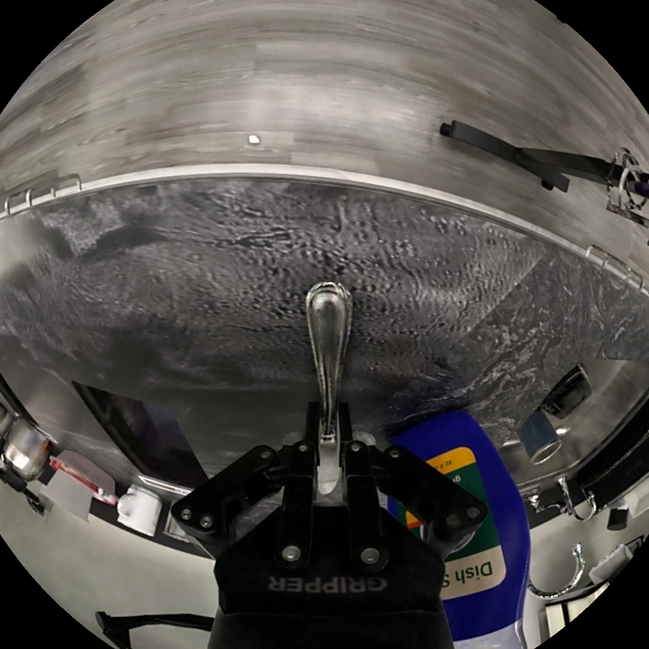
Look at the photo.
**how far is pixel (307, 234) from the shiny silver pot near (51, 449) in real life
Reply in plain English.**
Straight-line distance, the shiny silver pot near (51, 449) to pixel (307, 234): 29.2 in.

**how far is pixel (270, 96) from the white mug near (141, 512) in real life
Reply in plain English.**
Straight-line distance, the white mug near (141, 512) to pixel (270, 96): 47.0 in.

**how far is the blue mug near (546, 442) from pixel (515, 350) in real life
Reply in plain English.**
Straight-line distance, pixel (515, 350) to the blue mug near (546, 442): 18.9 in.

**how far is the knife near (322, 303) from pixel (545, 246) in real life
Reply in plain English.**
Straight-line distance, pixel (545, 246) to the knife near (322, 303): 5.5 in.

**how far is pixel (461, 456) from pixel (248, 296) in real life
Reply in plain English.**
Straight-line distance, pixel (248, 296) to pixel (461, 456): 7.1 in.

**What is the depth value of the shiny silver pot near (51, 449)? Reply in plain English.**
From where the picture was taken, the shiny silver pot near (51, 449) is about 13.0 in away.

